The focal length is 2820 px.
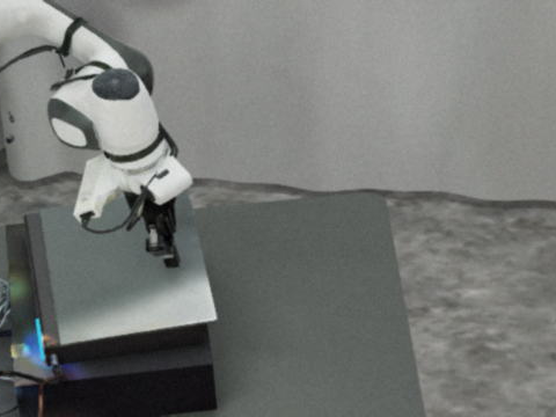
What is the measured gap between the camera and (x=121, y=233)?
444.3 cm

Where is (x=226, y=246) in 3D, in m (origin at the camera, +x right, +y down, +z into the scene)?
(-0.084, 0.062, 4.624)

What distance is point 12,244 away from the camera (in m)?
4.509

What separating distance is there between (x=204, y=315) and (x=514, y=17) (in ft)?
5.970

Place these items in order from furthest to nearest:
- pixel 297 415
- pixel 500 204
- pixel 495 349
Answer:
pixel 500 204 > pixel 495 349 > pixel 297 415

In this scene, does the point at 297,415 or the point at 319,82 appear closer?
the point at 297,415

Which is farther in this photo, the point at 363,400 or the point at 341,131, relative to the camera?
the point at 341,131

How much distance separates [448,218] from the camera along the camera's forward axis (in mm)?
6176

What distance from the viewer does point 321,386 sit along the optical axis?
170.72 inches

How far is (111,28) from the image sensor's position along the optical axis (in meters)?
6.055

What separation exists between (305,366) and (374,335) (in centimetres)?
12.9

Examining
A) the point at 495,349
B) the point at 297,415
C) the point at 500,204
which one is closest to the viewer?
the point at 297,415

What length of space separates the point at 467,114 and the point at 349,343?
1.727 m

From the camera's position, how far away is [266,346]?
173.91 inches

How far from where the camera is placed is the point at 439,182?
6198mm

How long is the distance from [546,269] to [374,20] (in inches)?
25.41

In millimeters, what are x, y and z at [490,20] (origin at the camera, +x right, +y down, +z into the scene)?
(444, -393, 5898)

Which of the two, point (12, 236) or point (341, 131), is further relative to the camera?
point (341, 131)

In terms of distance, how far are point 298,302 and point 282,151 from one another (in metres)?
1.721

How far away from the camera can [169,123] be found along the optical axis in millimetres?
6189

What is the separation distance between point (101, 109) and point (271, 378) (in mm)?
532

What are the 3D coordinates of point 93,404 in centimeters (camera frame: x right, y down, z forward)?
(-28.0, 29.7, 427.4)

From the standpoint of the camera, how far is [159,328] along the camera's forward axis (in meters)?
4.253
